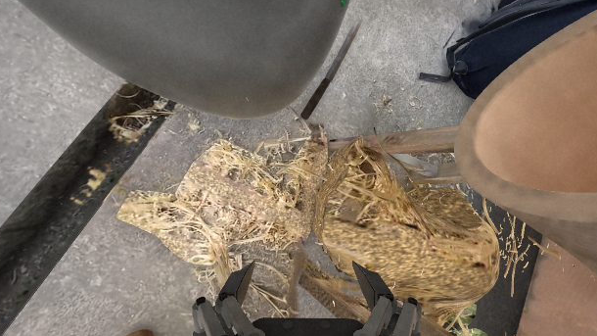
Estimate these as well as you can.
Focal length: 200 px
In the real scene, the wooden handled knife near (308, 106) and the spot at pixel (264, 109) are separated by 0.186 m, point to point.
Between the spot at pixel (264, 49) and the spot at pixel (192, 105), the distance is 0.195 m.
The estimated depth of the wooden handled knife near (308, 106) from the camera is 0.555 m.
